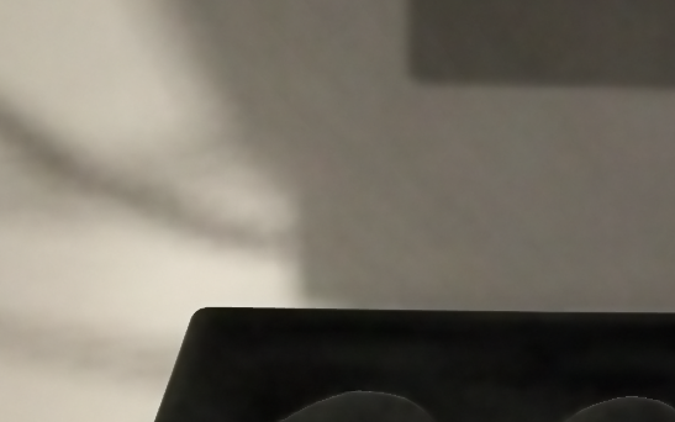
In this image, the depth of the spot at pixel (73, 10) is roughly 15.7 centimetres.
Going straight from the spot at pixel (274, 183) to the spot at pixel (115, 89) covers 2.4 centimetres.
In the comparison between the spot at pixel (115, 89) and the spot at pixel (601, 407), the closer to the camera is the spot at pixel (601, 407).
Of the spot at pixel (478, 421) and the spot at pixel (427, 106), the camera is closer to the spot at pixel (478, 421).
The distance from the camera to the spot at pixel (528, 58) is 15.5 centimetres.
The distance of the spot at pixel (528, 58) from the spot at pixel (427, 106) is about 1.4 centimetres.
As far as I can tell, the spot at pixel (274, 183) is 16.8 centimetres from the camera.
